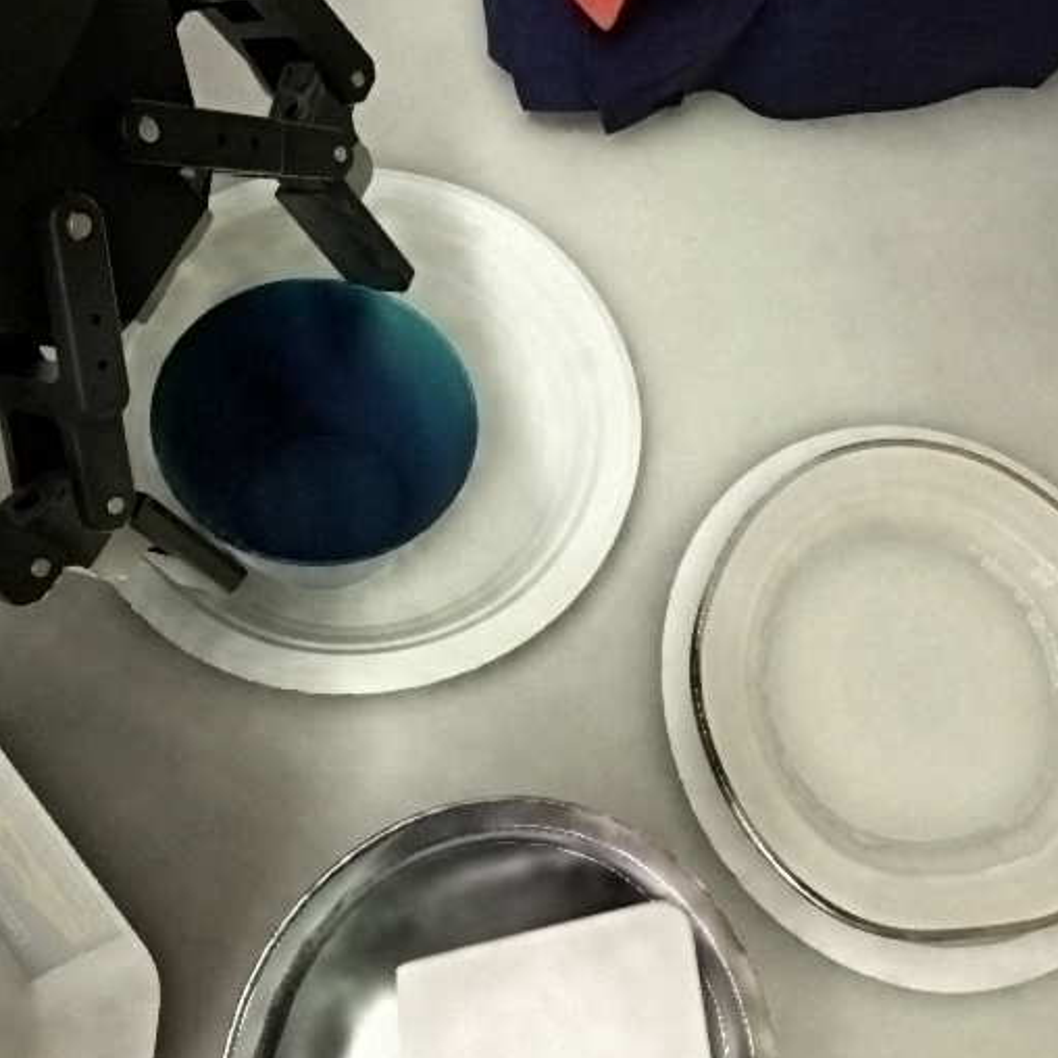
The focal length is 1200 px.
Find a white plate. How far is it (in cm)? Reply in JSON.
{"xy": [877, 580], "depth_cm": 40.3}
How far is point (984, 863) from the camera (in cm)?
36.5
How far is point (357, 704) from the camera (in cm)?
36.0
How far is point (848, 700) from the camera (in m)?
0.385
